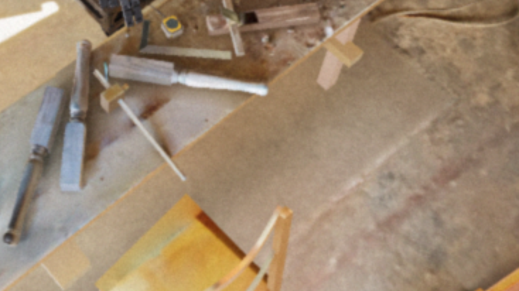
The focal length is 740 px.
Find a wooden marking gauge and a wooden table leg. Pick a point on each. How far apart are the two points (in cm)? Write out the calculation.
Wooden marking gauge: pixel (106, 99), depth ≈ 228.3 cm
Wooden table leg: pixel (37, 143), depth ≈ 225.8 cm
Gap in the image plane ≈ 24.7 cm
Depth gap = 228.3 - 225.8 = 2.5 cm
Total distance = sqrt(gap in the image plane^2 + depth gap^2) = sqrt(24.7^2 + 2.5^2) = 24.8 cm
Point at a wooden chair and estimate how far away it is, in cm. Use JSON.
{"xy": [181, 257], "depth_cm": 240.1}
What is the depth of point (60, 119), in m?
2.357
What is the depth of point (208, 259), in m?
2.399
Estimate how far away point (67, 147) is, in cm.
225.3
